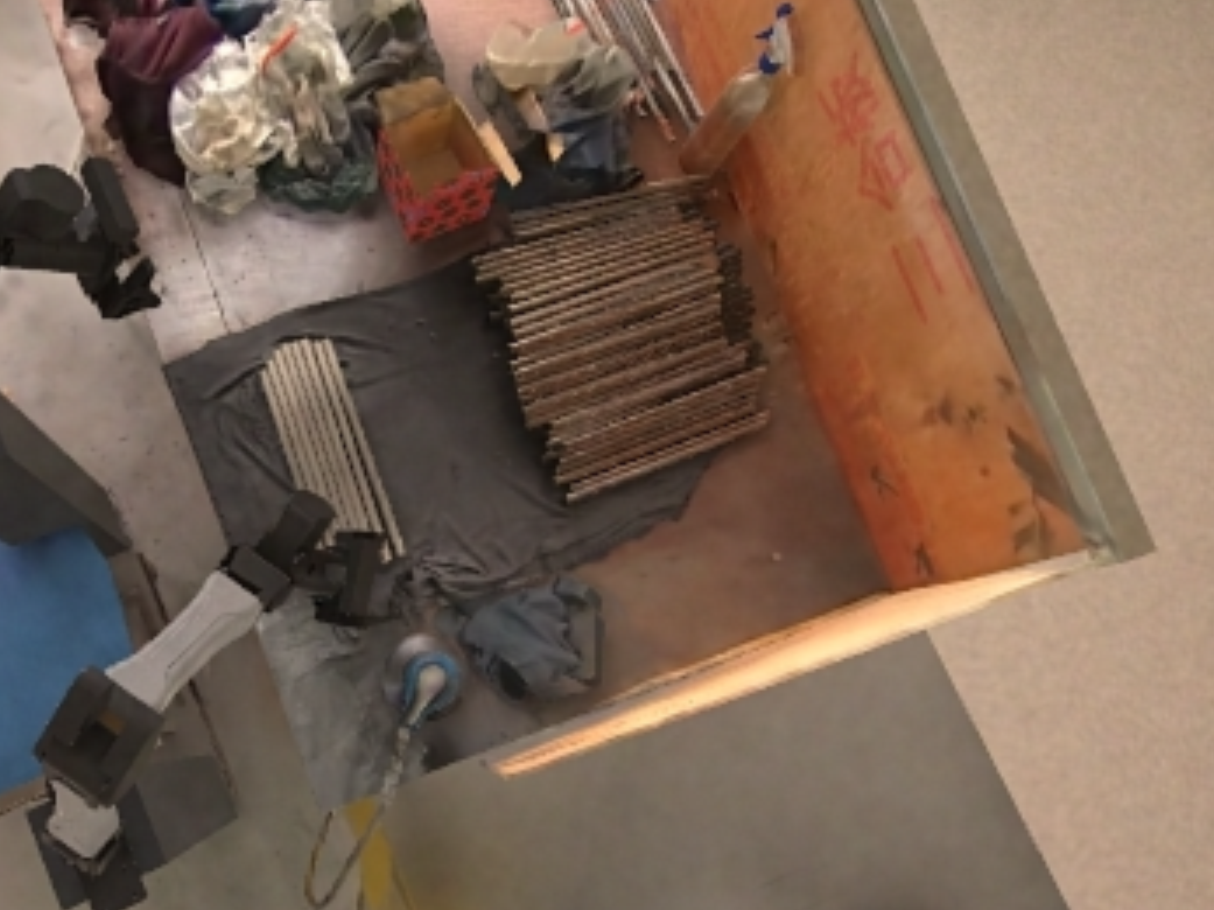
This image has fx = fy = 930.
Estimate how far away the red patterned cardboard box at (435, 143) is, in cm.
131.7
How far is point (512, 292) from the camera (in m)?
1.419
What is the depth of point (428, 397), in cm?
140.5
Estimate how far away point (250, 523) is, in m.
1.332
